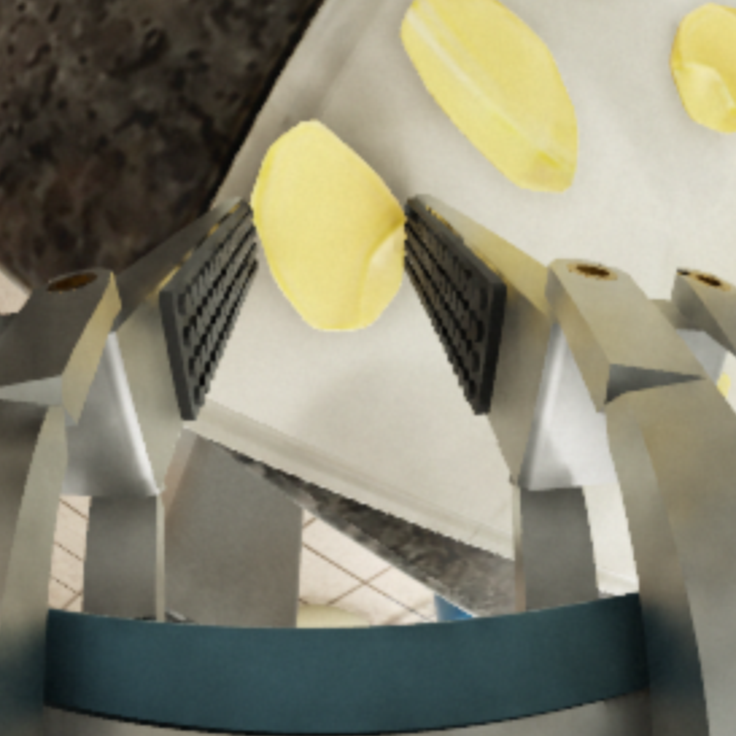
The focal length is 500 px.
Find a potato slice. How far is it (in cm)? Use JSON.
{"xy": [349, 257], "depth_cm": 12.8}
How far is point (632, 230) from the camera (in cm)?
13.7
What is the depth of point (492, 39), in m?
0.108
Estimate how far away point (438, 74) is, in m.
0.114
